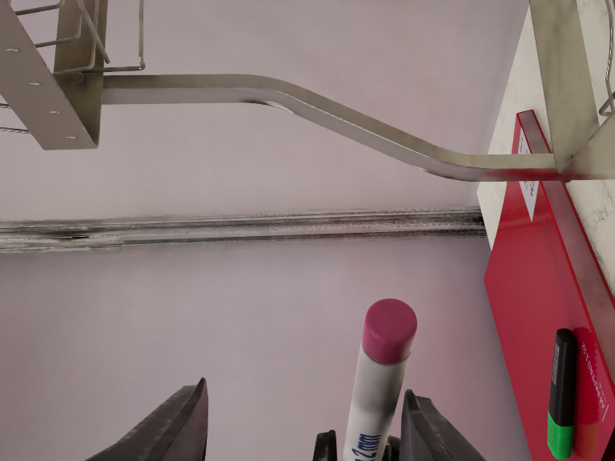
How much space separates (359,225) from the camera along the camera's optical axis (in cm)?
89.8

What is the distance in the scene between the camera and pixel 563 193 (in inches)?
23.74

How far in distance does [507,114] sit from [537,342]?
244 mm

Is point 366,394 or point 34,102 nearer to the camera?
point 366,394

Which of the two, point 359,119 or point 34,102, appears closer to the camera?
point 34,102

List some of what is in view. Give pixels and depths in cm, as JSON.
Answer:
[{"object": "silver metal dish rack", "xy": [55, 115], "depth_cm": 37.4}]

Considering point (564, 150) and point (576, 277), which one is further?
point (576, 277)

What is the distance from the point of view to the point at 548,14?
1.486 feet

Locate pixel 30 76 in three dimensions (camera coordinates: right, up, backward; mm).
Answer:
(-128, 71, -338)

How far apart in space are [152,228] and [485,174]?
557 millimetres

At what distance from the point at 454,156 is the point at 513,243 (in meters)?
0.339

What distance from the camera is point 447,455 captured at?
11.4cm

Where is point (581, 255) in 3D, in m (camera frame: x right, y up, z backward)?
(0.209, -0.019, -0.557)

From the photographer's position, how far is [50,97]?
356 mm

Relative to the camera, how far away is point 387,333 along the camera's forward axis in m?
0.124

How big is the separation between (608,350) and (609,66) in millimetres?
201

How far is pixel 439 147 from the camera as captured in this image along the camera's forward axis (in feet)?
1.389

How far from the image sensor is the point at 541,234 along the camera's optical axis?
0.628m
